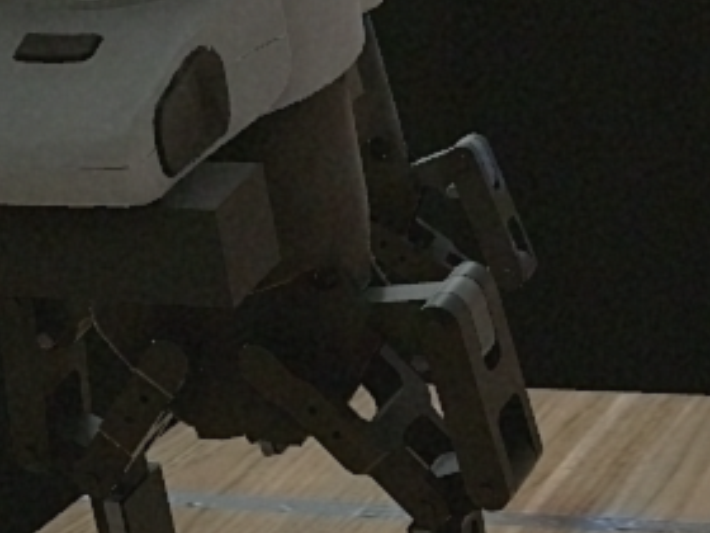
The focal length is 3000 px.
- the point at x=41, y=432 z distance from camera: 82 cm
- estimated depth of the point at x=574, y=328: 276 cm
- the point at x=226, y=298 distance from the point at x=193, y=16: 7 cm
- more distant: the point at x=368, y=282 or the point at x=381, y=130: the point at x=381, y=130
- dist the point at x=252, y=239 to the point at x=368, y=282: 8 cm
- the point at x=193, y=16 distance from viewpoint: 69 cm
- viewer distance to the point at x=226, y=298: 69 cm
